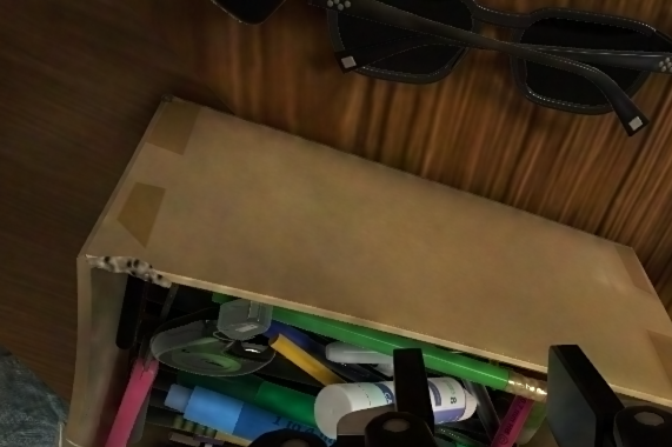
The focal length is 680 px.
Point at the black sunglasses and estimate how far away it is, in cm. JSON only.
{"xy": [587, 74], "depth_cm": 24.1}
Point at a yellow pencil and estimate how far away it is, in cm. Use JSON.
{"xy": [293, 354], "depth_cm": 28.9}
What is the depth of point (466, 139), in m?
0.30
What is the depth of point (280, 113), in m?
0.28
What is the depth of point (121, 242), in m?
0.20
